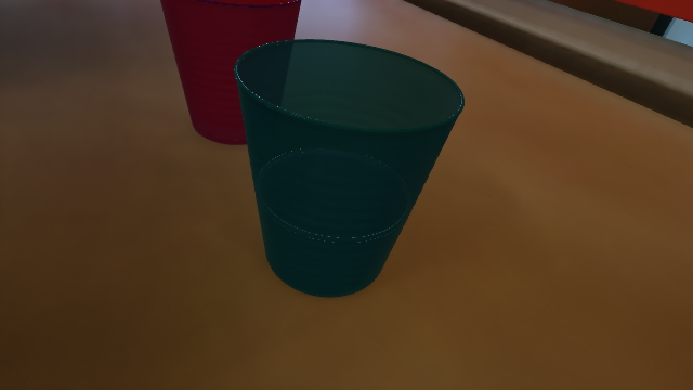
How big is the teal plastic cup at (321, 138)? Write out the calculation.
Actual size ≈ 9.2 cm
Opposite edges: (265, 252), (369, 45)
Size in pixels = √((369 - 265)² + (252 - 45)²) = 232 px
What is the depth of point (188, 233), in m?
0.182
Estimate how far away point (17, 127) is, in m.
0.229
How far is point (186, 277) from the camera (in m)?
0.162
